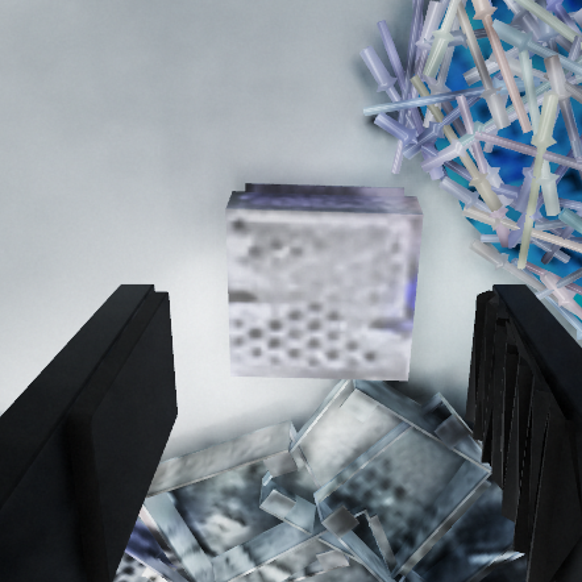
The picture puts the point at (216, 108) at a depth of 147 millimetres.
A straight line from the point at (216, 108) to the point at (12, 528) would be 97 millimetres long.
The camera is separated from the point at (237, 490) by 192 millimetres.
